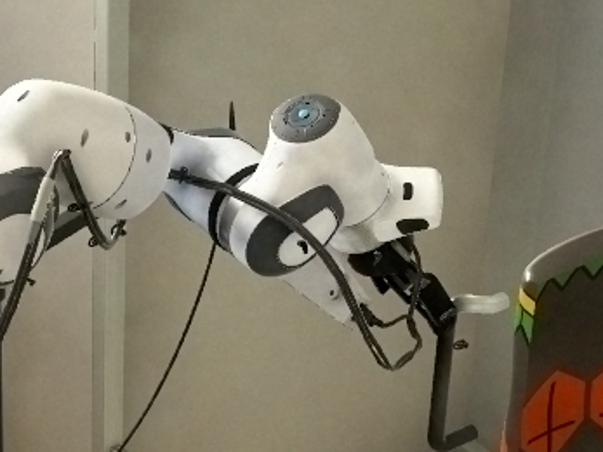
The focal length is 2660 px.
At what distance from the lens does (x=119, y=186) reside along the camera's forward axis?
2.42 metres

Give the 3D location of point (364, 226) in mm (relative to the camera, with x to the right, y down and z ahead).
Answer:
(63, 1, 2678)

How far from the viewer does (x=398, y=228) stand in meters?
2.69

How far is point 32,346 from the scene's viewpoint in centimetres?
383.5

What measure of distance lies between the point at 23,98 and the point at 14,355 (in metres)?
1.55

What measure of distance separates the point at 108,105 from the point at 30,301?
4.639 feet

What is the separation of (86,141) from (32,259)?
0.549ft

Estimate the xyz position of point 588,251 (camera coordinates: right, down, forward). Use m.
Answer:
(0.170, 0.015, 1.578)

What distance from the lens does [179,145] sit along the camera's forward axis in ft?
8.62

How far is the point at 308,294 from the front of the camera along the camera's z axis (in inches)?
106.71

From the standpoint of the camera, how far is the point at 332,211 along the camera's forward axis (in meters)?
2.62

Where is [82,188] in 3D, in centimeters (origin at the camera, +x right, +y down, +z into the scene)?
(-19.8, -3.4, 240.1)

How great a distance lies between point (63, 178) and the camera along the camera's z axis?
2380 millimetres

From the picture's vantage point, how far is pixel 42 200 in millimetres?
2268

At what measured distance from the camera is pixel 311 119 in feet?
8.53
